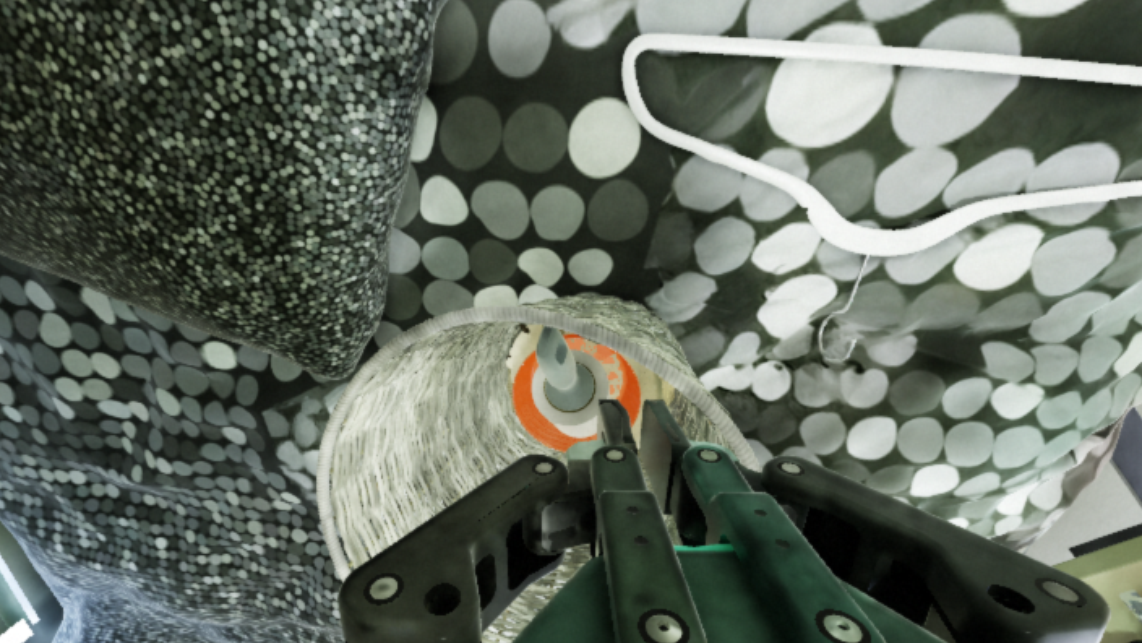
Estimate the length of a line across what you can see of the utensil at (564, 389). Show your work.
Real size ≈ 6.2 cm
Edge pixels: (552, 423), (580, 350)
Size in the image = √((580 - 552)² + (423 - 350)²) = 78 px
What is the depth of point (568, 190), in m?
0.435
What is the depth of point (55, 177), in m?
0.370
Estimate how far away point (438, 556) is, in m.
0.088
